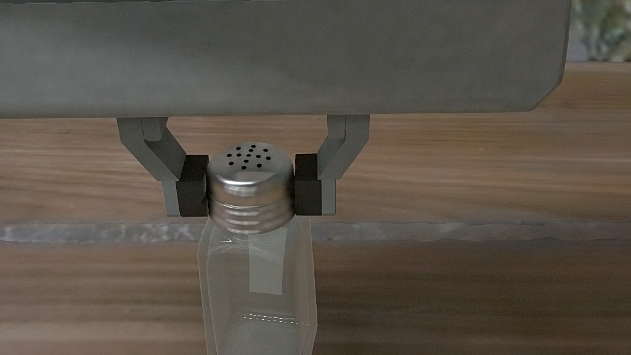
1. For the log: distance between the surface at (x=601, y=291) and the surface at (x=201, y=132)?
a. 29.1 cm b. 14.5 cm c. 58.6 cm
a
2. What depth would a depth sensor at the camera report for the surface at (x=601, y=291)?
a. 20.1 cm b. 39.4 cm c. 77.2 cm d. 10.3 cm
b
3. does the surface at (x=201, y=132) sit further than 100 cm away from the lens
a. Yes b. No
b
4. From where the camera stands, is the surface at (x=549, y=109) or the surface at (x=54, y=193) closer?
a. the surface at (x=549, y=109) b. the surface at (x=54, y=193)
b
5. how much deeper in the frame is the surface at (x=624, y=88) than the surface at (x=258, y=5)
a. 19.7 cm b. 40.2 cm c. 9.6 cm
b
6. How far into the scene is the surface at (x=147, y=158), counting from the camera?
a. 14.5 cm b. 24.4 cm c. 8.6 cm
b
